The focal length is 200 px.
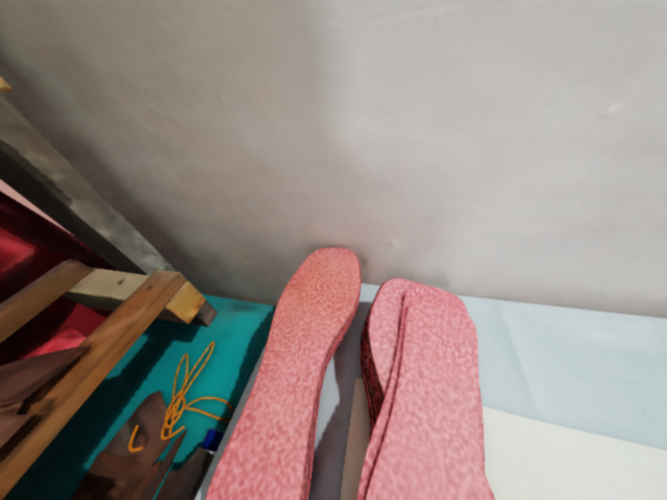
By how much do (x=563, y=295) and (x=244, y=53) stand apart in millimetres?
425

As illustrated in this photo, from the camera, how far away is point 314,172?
0.676ft

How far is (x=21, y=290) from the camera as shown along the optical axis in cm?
27.6

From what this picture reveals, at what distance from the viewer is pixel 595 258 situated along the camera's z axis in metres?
0.21

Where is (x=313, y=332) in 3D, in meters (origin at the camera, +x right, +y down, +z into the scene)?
(-0.020, 0.082, 0.197)

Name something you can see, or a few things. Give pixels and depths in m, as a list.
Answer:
- pink insole (434, 426): 0.131 m
- dark brown scraps (115, 464): 0.272 m
- dark brown pointed scrap (29, 374): 0.177 m
- orange cord (174, 411): 0.307 m

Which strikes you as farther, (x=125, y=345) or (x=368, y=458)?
(x=125, y=345)

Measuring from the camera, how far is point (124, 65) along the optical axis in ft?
0.57

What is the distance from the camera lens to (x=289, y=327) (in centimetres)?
20.2

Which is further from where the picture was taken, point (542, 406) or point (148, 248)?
point (148, 248)

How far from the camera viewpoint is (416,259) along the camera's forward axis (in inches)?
10.33

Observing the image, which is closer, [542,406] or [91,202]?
[542,406]

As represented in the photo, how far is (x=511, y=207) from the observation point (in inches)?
7.44

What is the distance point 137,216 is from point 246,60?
0.32 meters

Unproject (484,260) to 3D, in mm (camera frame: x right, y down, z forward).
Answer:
(182, 13, 240)

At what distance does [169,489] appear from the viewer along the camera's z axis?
214mm

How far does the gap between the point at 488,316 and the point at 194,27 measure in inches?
15.87
